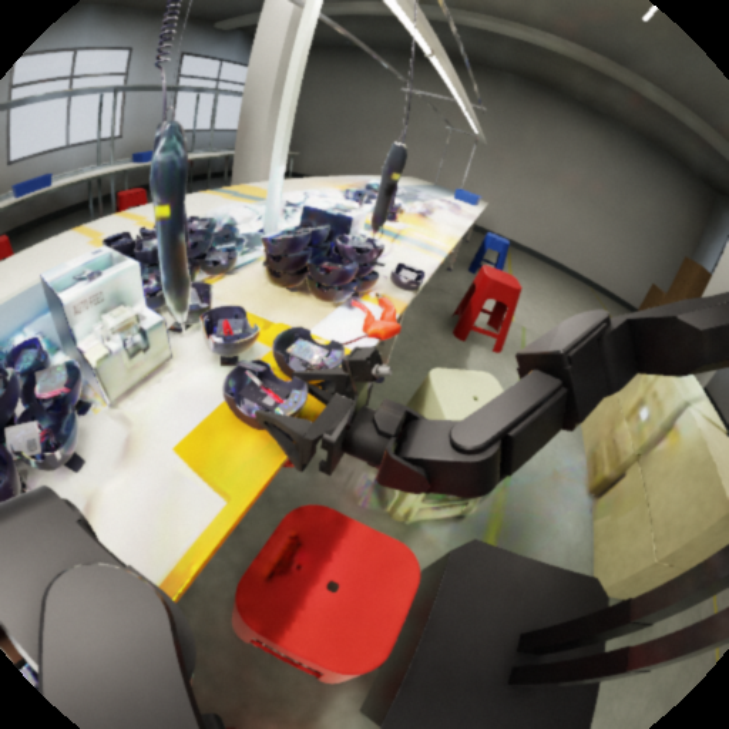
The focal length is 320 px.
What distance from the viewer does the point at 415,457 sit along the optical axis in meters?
0.291

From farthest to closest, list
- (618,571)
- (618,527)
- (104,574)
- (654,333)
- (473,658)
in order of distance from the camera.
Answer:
(618,527) > (618,571) > (473,658) > (654,333) > (104,574)

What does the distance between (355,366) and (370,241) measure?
48.8 cm

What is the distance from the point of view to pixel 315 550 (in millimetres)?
463

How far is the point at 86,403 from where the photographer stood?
0.311m

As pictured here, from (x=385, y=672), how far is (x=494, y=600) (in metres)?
0.336

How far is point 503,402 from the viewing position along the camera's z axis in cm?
30.7

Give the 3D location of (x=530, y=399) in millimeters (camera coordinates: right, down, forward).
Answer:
(171, 36, 297)

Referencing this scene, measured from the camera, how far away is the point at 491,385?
94.5 centimetres

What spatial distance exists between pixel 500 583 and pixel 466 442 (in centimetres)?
66.8

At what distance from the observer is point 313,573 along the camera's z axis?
1.416 feet

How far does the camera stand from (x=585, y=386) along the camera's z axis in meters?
0.309

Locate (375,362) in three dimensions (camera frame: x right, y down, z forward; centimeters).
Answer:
(1.0, -0.2, 28.4)

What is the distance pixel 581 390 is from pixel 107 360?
56.0 centimetres

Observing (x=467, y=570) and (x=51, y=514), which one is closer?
(x=51, y=514)

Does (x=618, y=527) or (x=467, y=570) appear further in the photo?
(x=618, y=527)

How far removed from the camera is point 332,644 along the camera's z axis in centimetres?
34.4
